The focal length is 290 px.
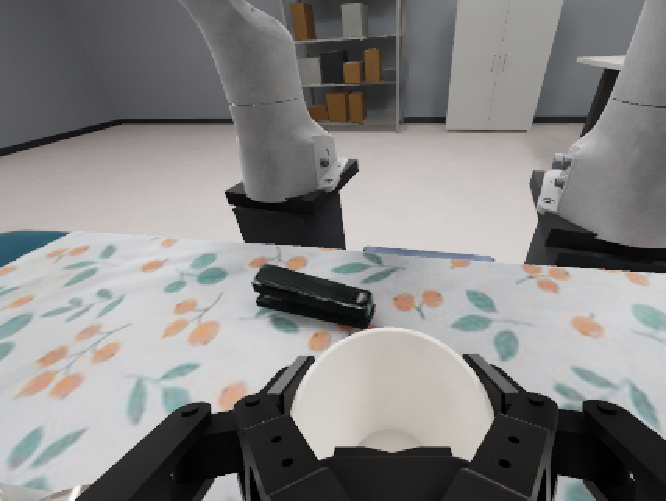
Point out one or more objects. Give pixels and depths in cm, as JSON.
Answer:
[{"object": "black stapler", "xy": [272, 286], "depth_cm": 28.0}]

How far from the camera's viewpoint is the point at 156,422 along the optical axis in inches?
9.22

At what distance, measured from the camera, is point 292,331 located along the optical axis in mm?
283

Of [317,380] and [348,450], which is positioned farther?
[317,380]

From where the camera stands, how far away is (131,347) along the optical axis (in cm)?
29.9

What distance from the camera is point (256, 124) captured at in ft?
1.42

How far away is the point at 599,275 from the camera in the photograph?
279mm

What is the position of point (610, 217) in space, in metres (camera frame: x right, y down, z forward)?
(0.320, -0.036, 0.290)

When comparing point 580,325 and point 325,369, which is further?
point 580,325

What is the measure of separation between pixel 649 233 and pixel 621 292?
0.08m

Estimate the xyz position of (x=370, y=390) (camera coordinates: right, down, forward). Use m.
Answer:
(0.023, 0.077, 0.156)

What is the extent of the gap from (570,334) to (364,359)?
214mm

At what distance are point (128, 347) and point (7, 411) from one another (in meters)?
0.08

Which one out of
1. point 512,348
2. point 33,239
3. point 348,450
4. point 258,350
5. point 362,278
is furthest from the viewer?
point 33,239

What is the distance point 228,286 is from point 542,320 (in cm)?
32.9

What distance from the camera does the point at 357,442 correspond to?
0.17 m

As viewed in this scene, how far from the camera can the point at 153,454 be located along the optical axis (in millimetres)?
83

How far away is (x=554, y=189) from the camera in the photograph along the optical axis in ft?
1.29
